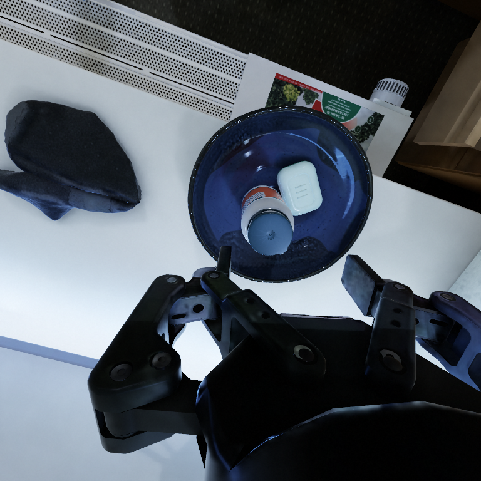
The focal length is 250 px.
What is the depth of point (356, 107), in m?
0.42
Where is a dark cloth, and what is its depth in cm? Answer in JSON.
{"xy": [53, 140], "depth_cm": 26.8}
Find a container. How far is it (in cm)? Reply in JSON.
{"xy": [267, 199], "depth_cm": 22.7}
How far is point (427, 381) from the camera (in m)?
0.07
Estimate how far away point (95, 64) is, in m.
0.41
